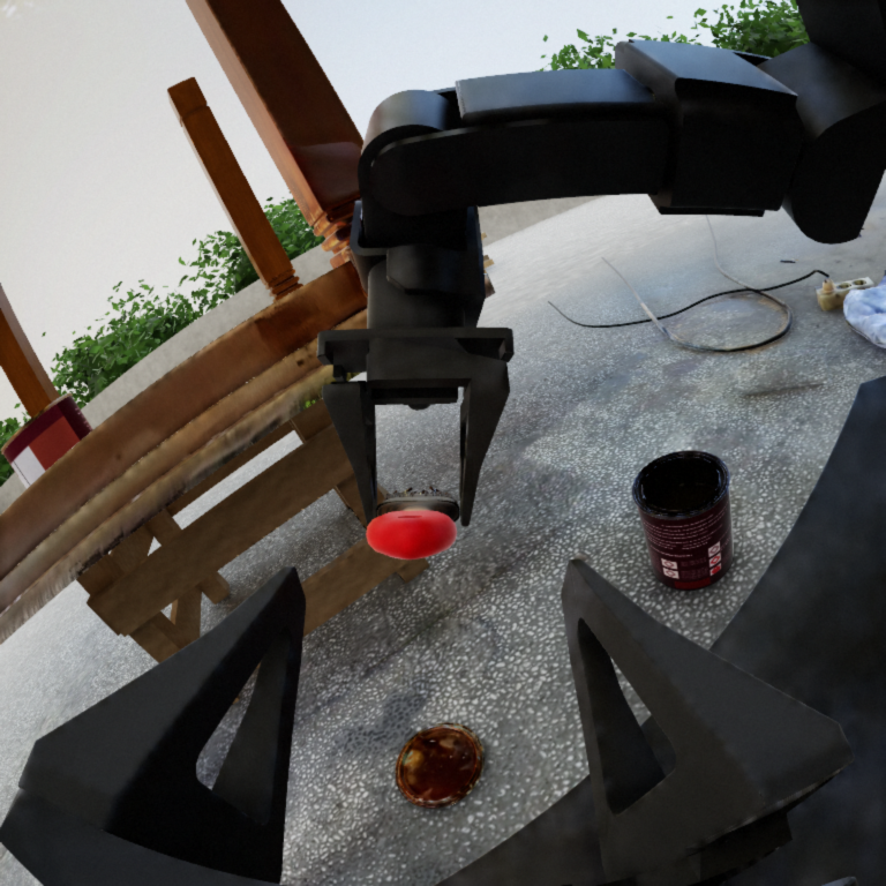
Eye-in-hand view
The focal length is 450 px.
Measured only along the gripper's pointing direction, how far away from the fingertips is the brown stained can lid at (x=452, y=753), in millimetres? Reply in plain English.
Something like 105 mm.
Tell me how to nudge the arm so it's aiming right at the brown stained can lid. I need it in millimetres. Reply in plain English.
I'd say 16 mm right and 406 mm down.
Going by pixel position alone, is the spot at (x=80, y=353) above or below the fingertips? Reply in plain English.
The spot at (x=80, y=353) appears above the fingertips in the picture.
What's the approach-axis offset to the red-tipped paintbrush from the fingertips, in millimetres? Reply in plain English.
Looks like 14 mm.
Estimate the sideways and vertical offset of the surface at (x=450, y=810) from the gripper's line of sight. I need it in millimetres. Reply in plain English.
Adjust 11 mm right and 406 mm down.
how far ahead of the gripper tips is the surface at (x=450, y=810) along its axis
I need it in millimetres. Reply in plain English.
38 mm more.
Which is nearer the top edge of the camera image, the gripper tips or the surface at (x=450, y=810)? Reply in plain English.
The gripper tips are closer to the top edge than the surface at (x=450, y=810).
